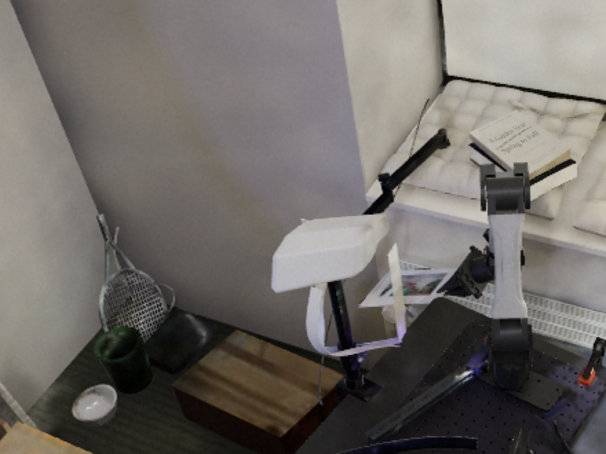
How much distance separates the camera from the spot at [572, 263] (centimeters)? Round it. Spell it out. Two hundred twelve centimetres
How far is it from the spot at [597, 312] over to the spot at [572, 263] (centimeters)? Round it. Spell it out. Fourteen centimetres
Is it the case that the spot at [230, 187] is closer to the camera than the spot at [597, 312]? Nope
